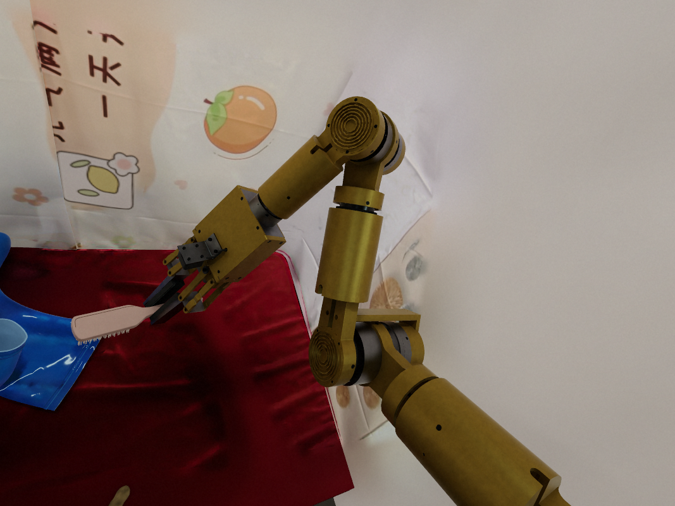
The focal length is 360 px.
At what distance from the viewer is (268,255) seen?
0.45m

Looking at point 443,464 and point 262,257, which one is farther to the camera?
point 262,257

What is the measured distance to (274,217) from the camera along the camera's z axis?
0.42m

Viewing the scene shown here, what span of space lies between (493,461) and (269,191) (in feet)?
1.10

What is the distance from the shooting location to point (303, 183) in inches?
15.37

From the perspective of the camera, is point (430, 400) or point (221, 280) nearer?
point (430, 400)

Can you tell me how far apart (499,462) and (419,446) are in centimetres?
7.4

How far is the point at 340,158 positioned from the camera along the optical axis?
383mm

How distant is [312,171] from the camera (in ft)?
1.26

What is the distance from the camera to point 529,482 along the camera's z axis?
284 millimetres

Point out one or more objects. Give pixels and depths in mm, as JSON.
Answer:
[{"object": "pink brush", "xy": [115, 322], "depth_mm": 468}]

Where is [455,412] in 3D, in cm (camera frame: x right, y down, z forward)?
(11.3, 15.2, 34.2)

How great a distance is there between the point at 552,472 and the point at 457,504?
0.276 ft

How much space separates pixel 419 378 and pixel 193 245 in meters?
0.31

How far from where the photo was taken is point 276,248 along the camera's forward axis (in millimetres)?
444

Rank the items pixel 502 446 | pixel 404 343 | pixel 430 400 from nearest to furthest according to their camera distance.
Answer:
1. pixel 502 446
2. pixel 430 400
3. pixel 404 343

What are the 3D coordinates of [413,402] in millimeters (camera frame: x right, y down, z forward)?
(76, 152, 363)

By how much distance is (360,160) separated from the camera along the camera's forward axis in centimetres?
40.1
